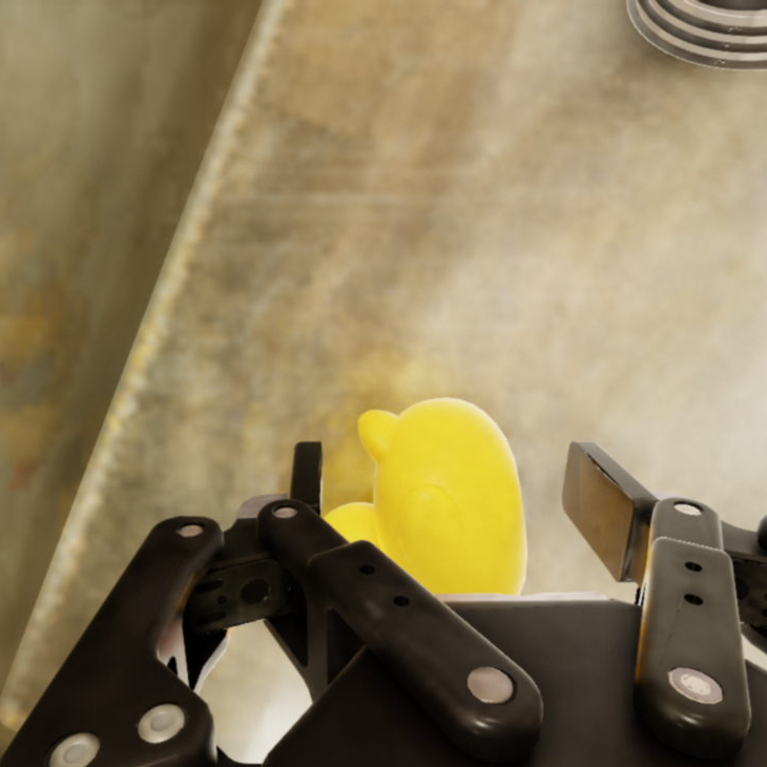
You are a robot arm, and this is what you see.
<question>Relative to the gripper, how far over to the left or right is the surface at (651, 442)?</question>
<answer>Right by 0.078 metres</answer>
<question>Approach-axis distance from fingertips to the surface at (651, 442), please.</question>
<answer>0.023 metres</answer>
